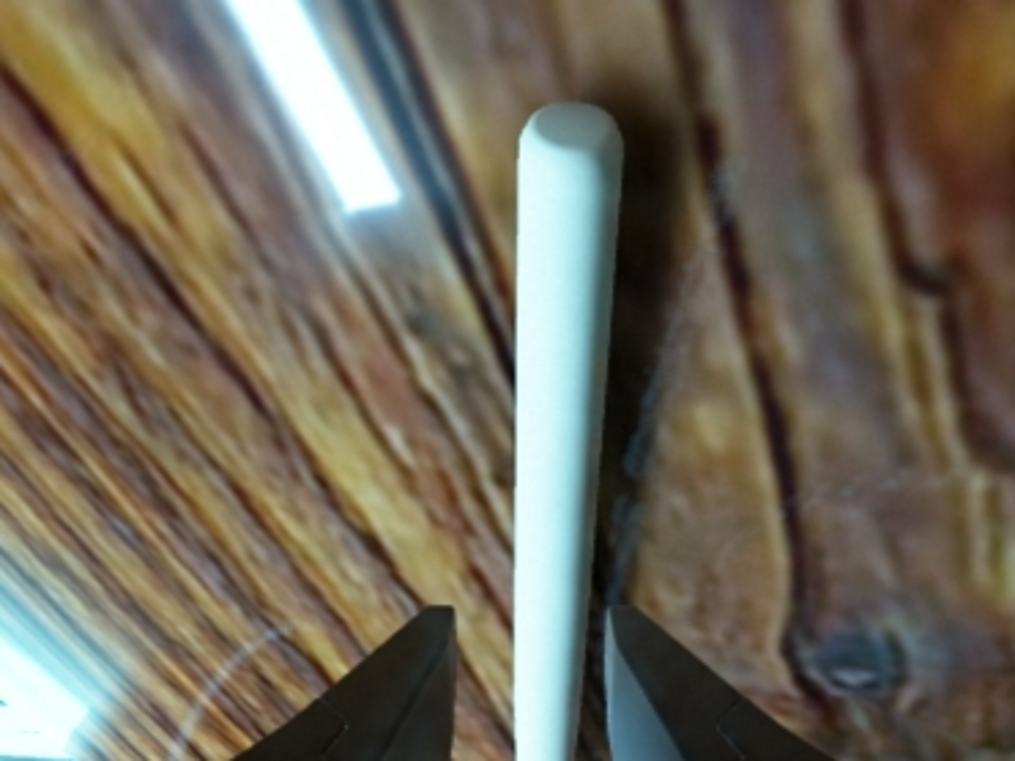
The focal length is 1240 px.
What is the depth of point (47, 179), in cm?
21.7
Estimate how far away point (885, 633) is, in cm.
24.7
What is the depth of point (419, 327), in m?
0.219
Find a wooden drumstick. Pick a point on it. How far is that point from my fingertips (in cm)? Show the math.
Where the fingertips would meet: at (530, 625), depth ≈ 17.2 cm
Wooden drumstick: at (584, 184), depth ≈ 16.5 cm
Forward = object depth - fingertip depth = 16.5 - 17.2 = -0.7 cm
Right of the fingertips ≈ 0.7 cm
Down from the fingertips ≈ -6.0 cm
Total distance = sqrt(forward^2 + right^2 + down^2) = sqrt((-0.7)^2 + 0.7^2 + (-6.0)^2) = 6.1 cm
